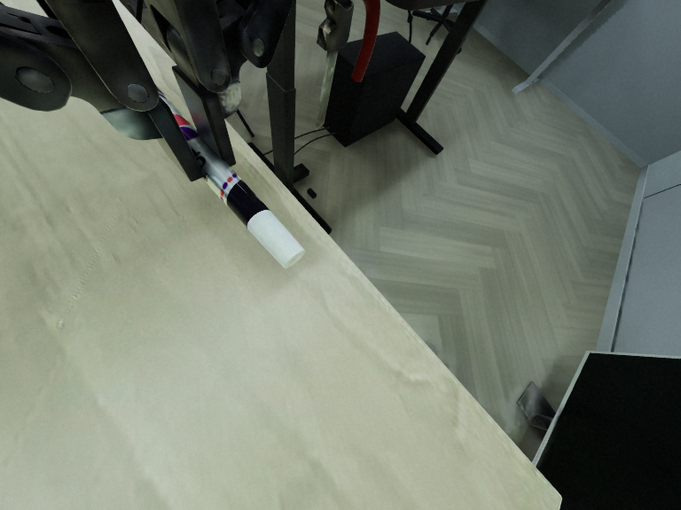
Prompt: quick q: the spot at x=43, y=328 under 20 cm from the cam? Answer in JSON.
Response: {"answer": true}

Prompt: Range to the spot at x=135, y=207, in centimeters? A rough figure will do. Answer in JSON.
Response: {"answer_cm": 12}

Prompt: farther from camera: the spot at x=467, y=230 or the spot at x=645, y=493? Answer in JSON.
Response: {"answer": "spot at x=467, y=230"}

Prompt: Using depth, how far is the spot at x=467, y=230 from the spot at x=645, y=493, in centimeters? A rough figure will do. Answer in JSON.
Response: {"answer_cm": 100}

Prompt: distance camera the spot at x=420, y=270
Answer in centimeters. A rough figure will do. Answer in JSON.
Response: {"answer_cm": 99}

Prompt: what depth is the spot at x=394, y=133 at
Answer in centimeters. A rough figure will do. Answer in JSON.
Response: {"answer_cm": 133}

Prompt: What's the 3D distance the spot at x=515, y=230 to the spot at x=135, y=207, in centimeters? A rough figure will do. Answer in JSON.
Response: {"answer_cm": 171}

